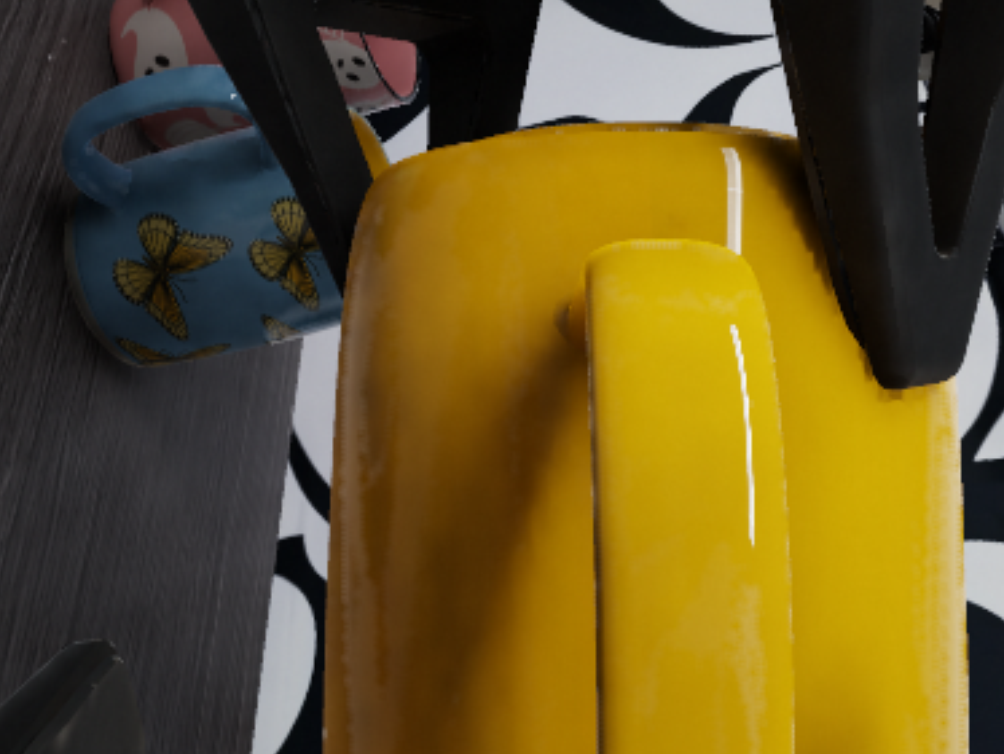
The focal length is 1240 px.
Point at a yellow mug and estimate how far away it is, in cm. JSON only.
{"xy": [691, 696], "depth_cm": 8.9}
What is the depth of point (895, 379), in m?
0.134
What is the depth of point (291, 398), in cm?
65.7
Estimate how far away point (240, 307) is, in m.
0.471
